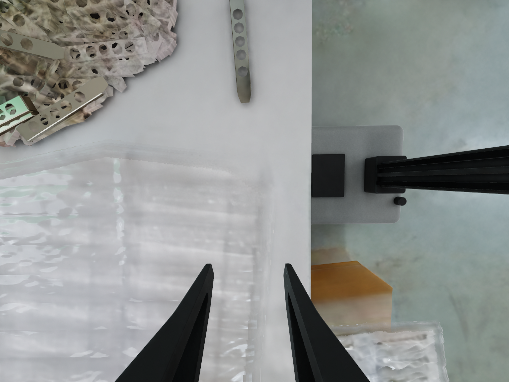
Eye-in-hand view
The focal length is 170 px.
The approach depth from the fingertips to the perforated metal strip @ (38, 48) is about 188 mm.
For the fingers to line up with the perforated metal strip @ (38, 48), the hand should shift 236 mm to the left.
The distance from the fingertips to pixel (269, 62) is 231 mm.
